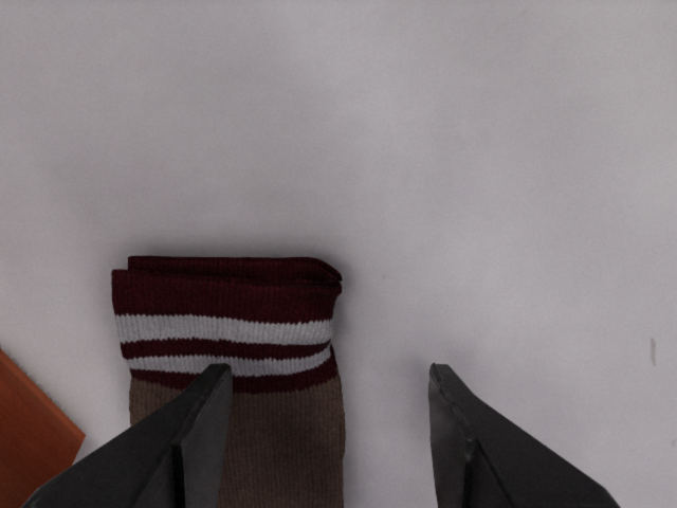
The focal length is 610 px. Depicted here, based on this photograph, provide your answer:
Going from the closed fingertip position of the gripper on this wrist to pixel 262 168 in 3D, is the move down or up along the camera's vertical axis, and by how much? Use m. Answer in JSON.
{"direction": "up", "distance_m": 0.075}

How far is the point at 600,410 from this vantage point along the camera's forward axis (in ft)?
0.814

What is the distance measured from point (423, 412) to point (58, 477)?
15.0cm

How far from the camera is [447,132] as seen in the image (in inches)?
7.53

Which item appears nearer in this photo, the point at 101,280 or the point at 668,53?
the point at 668,53

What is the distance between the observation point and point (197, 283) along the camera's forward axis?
18.9cm

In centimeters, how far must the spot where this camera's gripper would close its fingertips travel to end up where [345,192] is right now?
6.9

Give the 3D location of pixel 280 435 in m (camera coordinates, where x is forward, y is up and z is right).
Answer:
(0.240, -0.071, -0.023)

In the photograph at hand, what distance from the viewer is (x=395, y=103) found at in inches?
7.34

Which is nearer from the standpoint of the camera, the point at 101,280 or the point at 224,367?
the point at 224,367

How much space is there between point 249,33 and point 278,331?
0.301 ft

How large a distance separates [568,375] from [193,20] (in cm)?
18.5

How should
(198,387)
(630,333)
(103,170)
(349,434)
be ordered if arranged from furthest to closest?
(349,434) → (630,333) → (103,170) → (198,387)

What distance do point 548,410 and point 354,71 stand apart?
0.513ft

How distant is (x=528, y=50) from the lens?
18.0 cm

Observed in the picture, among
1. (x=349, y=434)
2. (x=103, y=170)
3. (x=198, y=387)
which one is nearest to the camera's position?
(x=198, y=387)

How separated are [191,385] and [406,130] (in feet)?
0.328

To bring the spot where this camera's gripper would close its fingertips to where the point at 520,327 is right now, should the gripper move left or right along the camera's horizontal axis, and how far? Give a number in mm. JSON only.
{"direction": "right", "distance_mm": 71}

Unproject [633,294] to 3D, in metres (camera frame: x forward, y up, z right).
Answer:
(0.222, -0.015, 0.107)

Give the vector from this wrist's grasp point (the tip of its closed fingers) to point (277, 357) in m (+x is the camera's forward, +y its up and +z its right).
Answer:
(0.011, 0.013, -0.018)

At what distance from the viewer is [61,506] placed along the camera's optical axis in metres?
0.120

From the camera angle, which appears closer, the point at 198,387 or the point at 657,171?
the point at 198,387

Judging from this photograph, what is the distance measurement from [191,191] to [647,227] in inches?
6.04

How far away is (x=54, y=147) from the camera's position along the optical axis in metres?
0.191

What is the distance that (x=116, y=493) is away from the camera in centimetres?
12.4

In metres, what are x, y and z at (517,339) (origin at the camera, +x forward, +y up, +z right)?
(0.230, -0.032, 0.067)

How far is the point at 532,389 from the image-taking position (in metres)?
0.242
